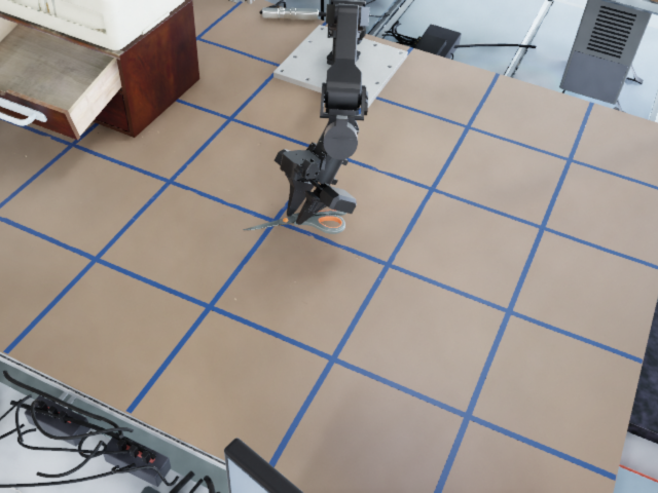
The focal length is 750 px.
Q1. What distance is the black cables at (x=93, y=426) from the camera at?
A1. 1.18 meters.

Q2. the depth at the silver metal cylinder at (x=301, y=14)?
A2. 1.97 meters.

Q3. Could you estimate how far the surface at (x=188, y=381) is from the camera?
A3. 1.21 meters.

Q4. Is the surface at (x=294, y=329) set back farther from the camera than the dark wooden drawer cabinet at (x=167, y=72)? Reply YES or NO.
A4. NO.

Q5. Compared with the surface at (x=116, y=136), is the surface at (x=231, y=431) closer to the camera? Reply YES or NO.
A5. YES.

Q6. What distance is the surface at (x=281, y=61) from the camera at?
A6. 1.85 meters.

